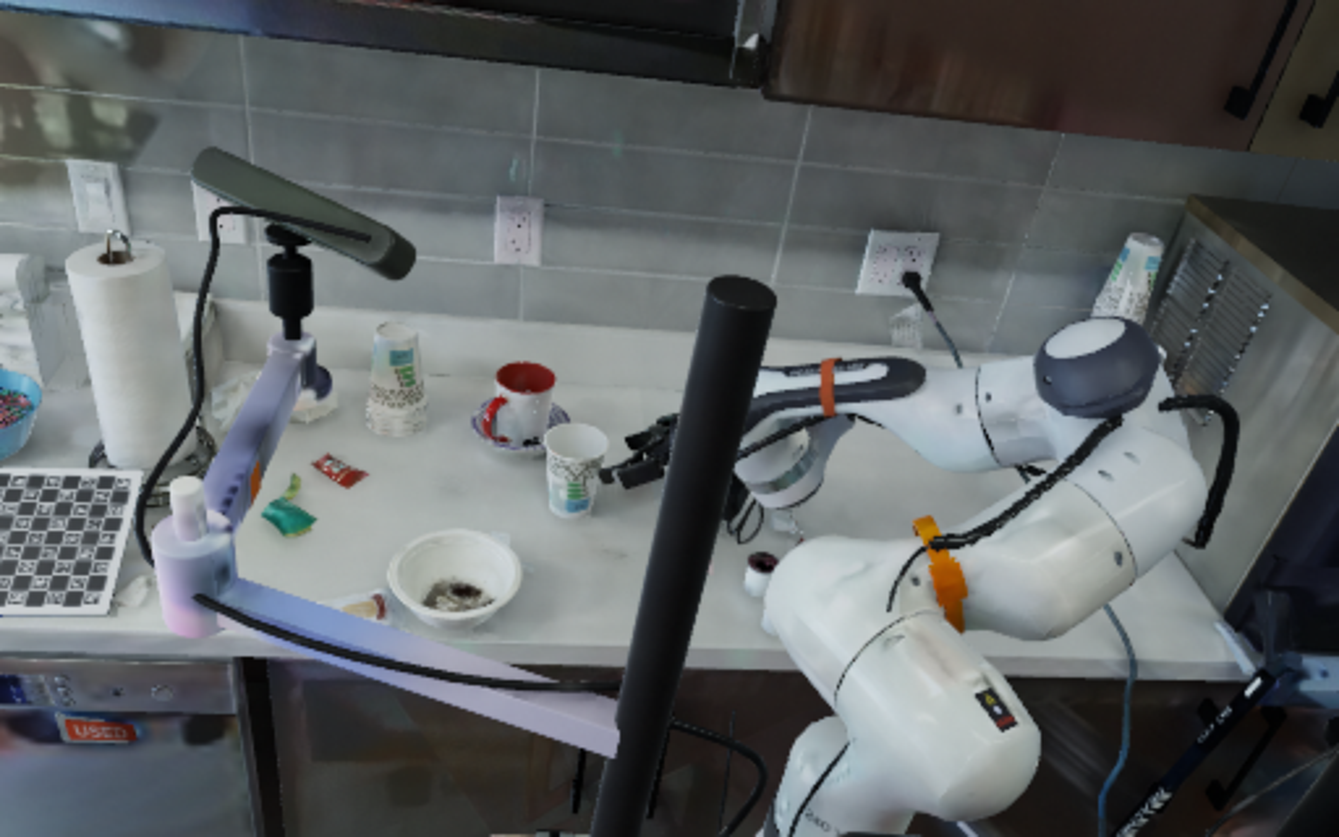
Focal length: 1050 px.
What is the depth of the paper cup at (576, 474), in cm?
146.3
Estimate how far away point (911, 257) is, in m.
1.704
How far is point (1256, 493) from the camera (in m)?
1.435
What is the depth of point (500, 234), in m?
1.612
